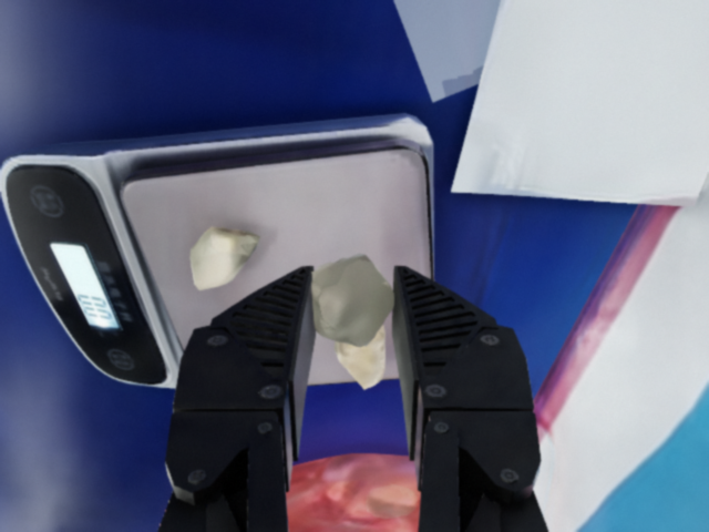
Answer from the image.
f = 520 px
the spot at pixel column 194, row 503 distance from lens: 9.2cm
depth to the spot at pixel column 495, row 487: 9.3cm
the spot at pixel column 149, row 146 distance to camera: 21.3cm
camera range to the spot at pixel column 65, row 185: 21.7cm
depth at the spot at pixel column 218, row 190: 20.5cm
3D distance between the spot at pixel column 65, row 185 and the spot at pixel column 495, row 487: 20.5cm
depth of the spot at pixel column 109, row 186: 21.7cm
